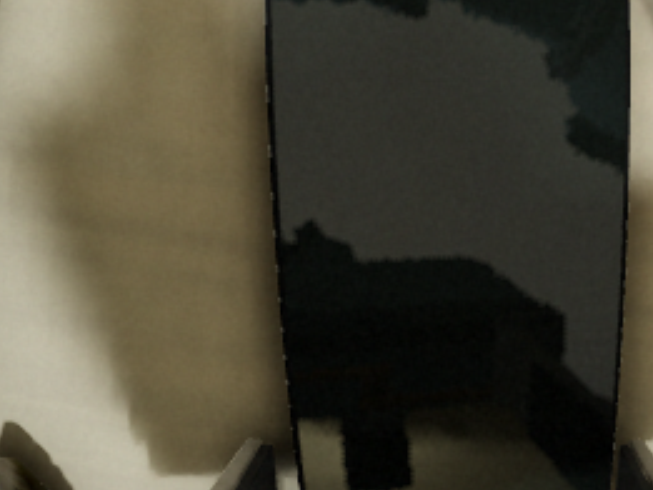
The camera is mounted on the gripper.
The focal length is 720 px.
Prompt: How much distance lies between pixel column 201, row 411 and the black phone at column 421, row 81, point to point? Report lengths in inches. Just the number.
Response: 3.9

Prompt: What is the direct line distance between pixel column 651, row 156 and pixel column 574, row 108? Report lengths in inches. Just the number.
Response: 1.1

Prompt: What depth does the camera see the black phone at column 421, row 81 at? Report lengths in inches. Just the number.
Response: 6.3

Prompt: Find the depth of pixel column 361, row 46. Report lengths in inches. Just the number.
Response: 6.3

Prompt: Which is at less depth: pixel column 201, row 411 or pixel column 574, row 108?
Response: pixel column 574, row 108

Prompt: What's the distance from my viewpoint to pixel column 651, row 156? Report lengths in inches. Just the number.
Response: 6.7

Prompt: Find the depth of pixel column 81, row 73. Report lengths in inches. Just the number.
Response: 6.7

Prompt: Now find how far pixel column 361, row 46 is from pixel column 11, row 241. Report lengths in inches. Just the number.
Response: 4.0

